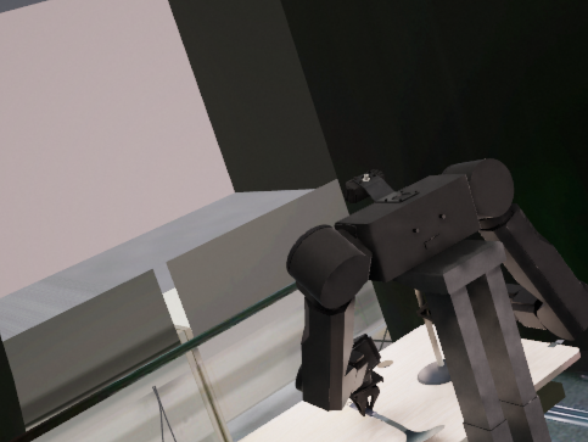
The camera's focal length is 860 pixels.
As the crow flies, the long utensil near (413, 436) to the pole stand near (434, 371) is 31 cm.
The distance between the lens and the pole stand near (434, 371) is 230 cm.
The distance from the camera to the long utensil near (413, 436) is 203 cm.
